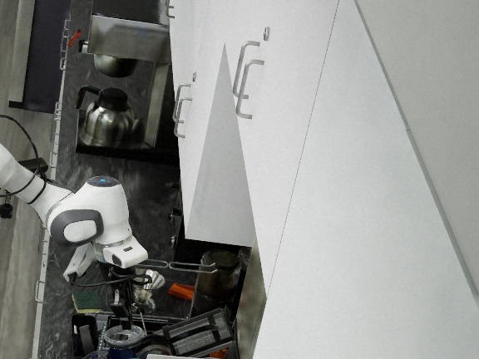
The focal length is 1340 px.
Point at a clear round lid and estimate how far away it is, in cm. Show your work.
Position in the image: (135, 336)
Edge pixels: (104, 336), (143, 336)
Size in the image = 143 - 104 = 39 px
Real size ~ 8.7 cm
Depth = focal length * real size / size in the image = 1340 * 8.7 / 39 = 298.9 cm
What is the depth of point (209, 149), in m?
2.898
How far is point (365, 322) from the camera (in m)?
1.374
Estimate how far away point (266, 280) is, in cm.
195.3
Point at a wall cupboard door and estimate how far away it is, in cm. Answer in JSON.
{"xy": [288, 113], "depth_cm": 195.1}
